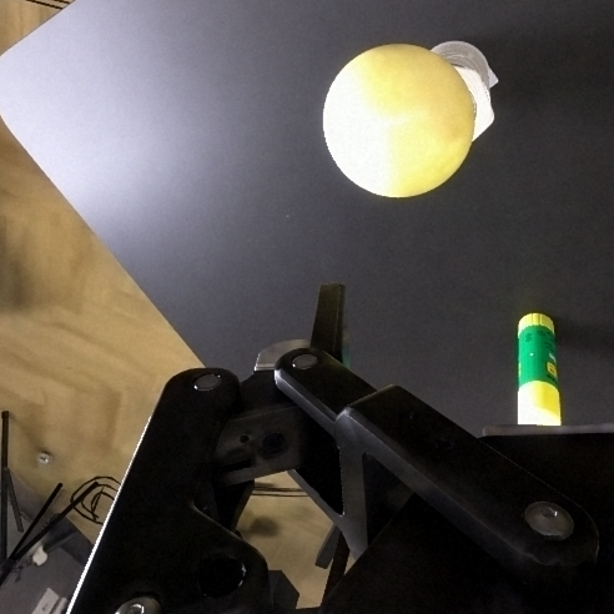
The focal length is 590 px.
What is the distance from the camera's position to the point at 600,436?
0.310 feet

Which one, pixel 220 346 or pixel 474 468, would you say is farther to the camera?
pixel 220 346

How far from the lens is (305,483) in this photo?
121mm

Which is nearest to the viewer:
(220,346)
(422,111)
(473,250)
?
(422,111)

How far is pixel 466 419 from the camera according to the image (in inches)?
24.24

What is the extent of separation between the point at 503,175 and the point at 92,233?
4.592ft

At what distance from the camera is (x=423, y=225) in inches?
19.16

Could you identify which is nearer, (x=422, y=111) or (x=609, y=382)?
(x=422, y=111)

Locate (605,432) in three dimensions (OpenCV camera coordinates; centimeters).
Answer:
(5.0, 2.1, 9.6)

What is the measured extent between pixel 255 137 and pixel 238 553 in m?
0.439

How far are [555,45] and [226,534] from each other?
1.301 feet

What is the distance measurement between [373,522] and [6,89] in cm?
54.7

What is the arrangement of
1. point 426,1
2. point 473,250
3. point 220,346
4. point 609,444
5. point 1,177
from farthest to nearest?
point 1,177 > point 220,346 > point 473,250 > point 426,1 > point 609,444

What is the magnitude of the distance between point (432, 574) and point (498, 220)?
42.5 centimetres

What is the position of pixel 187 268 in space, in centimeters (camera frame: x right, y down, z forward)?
(-11.6, -3.8, 59.5)

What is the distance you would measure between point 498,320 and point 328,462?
0.434 m

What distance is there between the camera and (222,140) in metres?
0.493

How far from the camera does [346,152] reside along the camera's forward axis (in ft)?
0.884

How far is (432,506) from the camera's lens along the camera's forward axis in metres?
0.083

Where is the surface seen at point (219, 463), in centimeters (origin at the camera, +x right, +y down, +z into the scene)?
(-1.6, 2.9, 11.6)

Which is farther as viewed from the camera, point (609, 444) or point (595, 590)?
point (609, 444)

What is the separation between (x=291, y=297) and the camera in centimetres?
57.9

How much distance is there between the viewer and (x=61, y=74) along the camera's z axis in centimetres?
49.9
